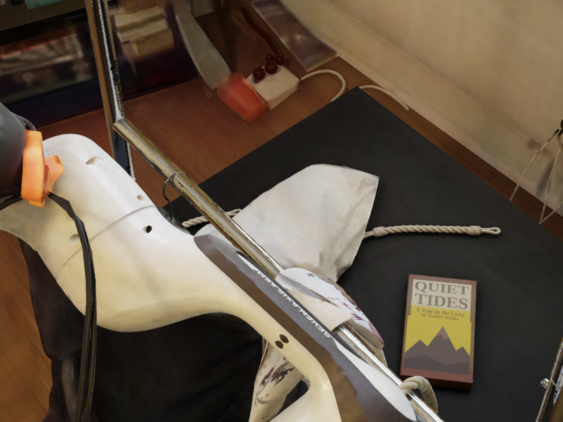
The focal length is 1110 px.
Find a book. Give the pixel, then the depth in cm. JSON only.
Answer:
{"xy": [452, 301], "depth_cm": 170.3}

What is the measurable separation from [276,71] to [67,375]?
1.13 meters

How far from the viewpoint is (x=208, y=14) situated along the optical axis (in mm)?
2880

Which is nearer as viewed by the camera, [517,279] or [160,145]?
[517,279]

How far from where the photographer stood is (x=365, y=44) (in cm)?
265.1

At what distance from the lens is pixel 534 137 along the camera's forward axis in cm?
236.3

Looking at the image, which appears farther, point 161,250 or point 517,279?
point 517,279

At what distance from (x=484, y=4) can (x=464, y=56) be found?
0.17 metres

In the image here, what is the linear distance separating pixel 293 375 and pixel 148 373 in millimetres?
465

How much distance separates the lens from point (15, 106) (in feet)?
8.72

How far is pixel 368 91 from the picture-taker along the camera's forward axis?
2.68 meters

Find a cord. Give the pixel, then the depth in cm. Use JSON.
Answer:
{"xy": [409, 228], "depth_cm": 180.7}

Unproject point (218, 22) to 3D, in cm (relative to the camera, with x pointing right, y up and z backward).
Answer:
(-16.2, 48.5, -285.7)

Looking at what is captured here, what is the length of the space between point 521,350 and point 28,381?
3.293 ft

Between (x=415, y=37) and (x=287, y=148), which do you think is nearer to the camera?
(x=287, y=148)

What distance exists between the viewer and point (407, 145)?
1.94 meters

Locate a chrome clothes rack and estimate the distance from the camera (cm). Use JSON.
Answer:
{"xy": [107, 77], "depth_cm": 135.3}

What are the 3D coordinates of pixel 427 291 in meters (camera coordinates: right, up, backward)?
(0.226, -0.125, -1.717)

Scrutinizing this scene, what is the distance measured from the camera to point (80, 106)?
2.65 m

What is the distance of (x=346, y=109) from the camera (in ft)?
6.58
